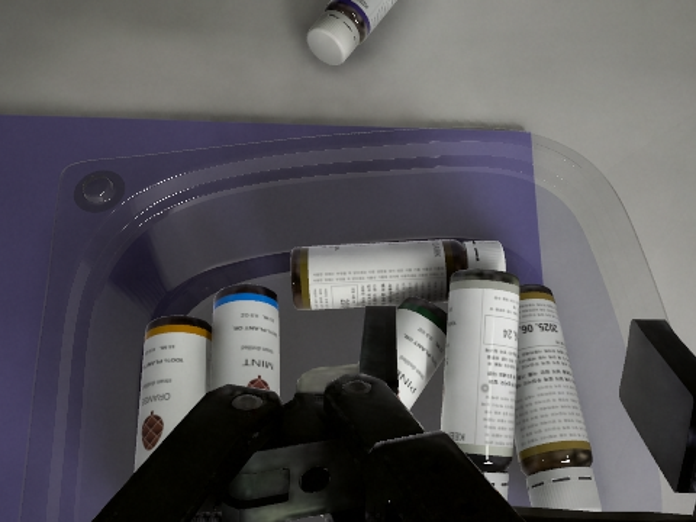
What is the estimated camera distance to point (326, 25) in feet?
1.05

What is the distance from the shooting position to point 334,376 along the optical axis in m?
0.14

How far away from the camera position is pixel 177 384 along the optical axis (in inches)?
9.28

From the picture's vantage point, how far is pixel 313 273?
0.25 meters

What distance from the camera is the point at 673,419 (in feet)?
0.45

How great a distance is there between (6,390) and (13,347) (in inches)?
0.68

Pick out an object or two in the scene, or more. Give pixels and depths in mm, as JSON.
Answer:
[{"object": "bottle", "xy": [495, 337], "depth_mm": 227}]

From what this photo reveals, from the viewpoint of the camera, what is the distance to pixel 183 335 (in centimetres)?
24.4

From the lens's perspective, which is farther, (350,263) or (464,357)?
(350,263)

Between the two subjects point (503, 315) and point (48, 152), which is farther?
point (48, 152)

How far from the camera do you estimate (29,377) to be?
268 millimetres

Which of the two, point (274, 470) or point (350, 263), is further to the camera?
point (350, 263)

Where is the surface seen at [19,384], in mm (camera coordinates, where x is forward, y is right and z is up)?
(266, -122, -46)

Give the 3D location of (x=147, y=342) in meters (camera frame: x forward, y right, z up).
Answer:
(0.247, -0.069, -0.028)

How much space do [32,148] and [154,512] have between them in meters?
0.27

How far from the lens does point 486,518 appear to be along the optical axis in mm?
86

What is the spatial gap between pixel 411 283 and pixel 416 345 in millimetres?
25

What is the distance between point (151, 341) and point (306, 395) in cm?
12.9
